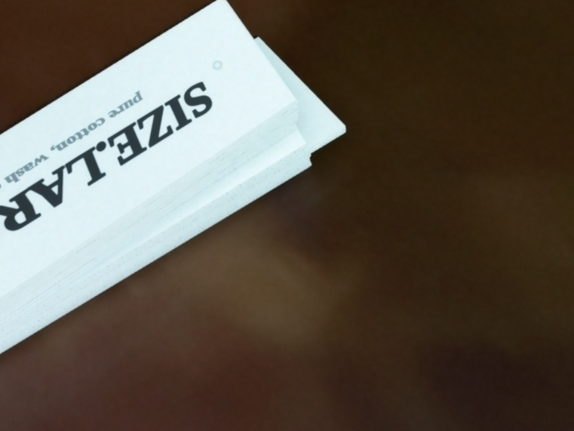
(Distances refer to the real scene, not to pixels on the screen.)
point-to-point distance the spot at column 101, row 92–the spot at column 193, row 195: 33 millimeters
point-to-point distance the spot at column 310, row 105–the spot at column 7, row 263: 88 millimeters
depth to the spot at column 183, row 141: 190 millimeters
